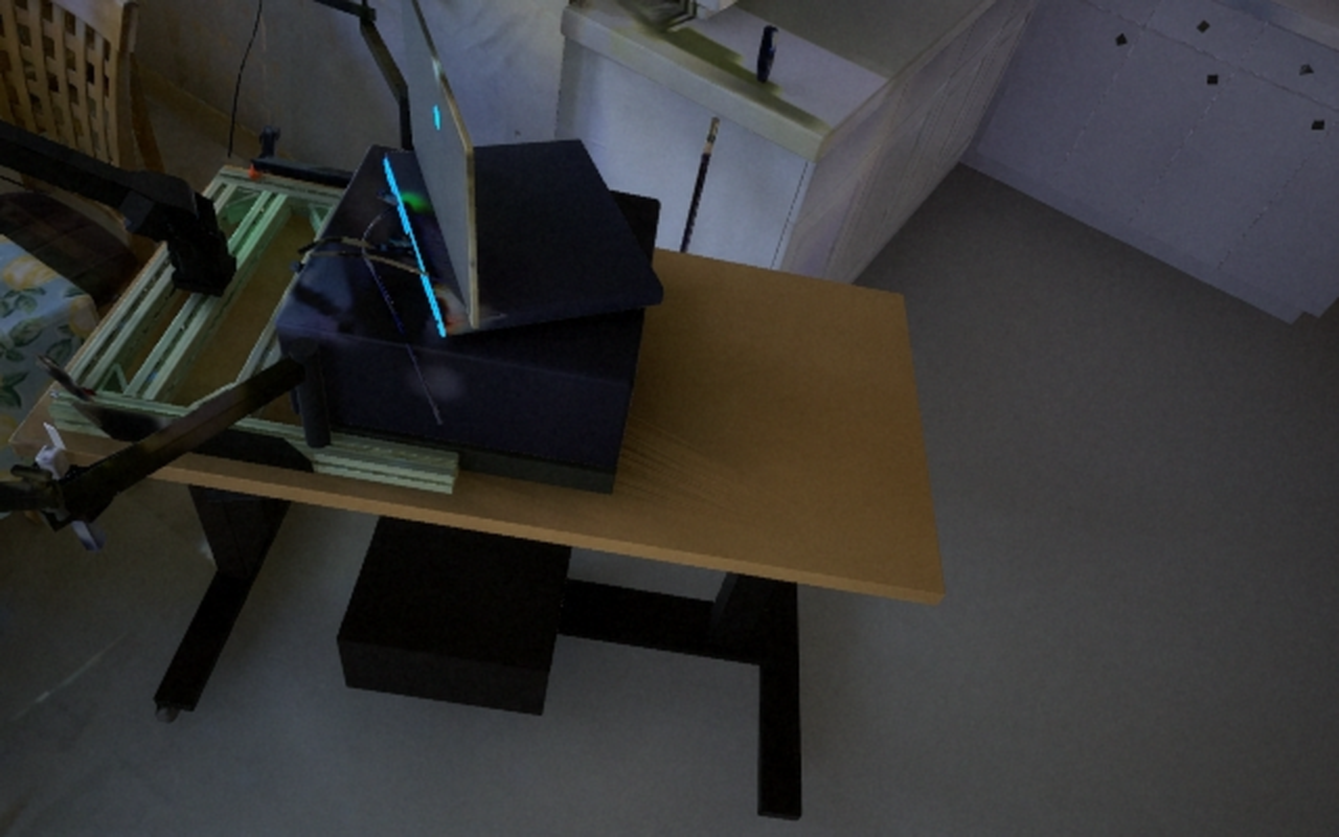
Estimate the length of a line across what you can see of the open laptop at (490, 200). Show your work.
Actual size ≈ 37.6 cm
Opposite edges: (403, 43), (557, 320)
Apparent size = √((557 − 403)² + (320 − 43)²) = 317 px
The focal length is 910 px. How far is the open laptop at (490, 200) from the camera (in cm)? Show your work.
Distance from the camera = focal length × actual size ÷ apparent size = 910 × 37.6 ÷ 317 = 107.9 cm
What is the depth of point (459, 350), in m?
1.029
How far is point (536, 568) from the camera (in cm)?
166.9
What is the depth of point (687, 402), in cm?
132.7
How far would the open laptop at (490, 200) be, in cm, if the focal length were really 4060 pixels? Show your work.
Distance from the camera = focal length × actual size ÷ apparent size = 4060 × 37.6 ÷ 317 = 481.6 cm
